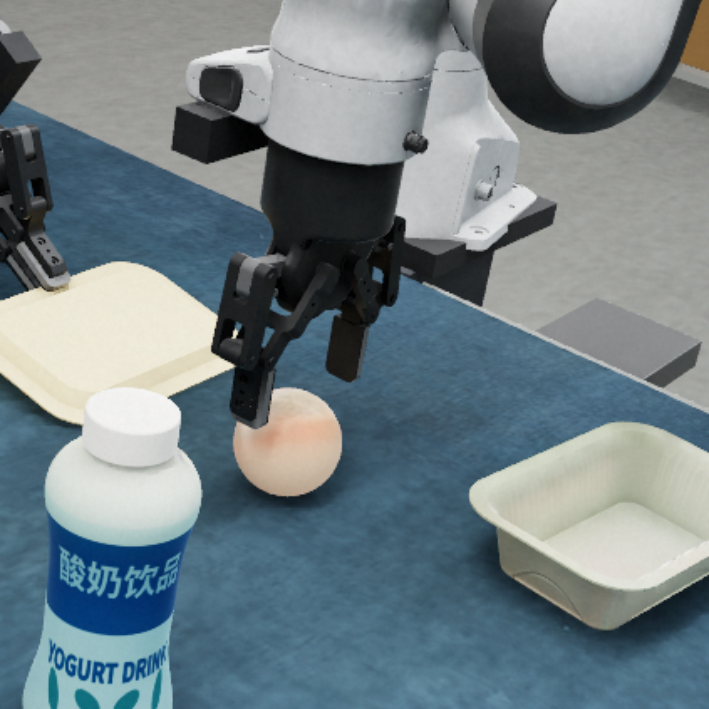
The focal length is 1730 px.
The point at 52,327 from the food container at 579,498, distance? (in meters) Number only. 0.353
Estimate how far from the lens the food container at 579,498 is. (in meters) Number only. 1.047
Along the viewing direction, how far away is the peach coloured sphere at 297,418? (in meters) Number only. 0.995
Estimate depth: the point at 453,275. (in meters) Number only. 1.438
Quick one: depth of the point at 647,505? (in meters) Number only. 1.082
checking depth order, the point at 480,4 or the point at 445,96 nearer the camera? point at 480,4
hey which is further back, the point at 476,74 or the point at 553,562 point at 476,74
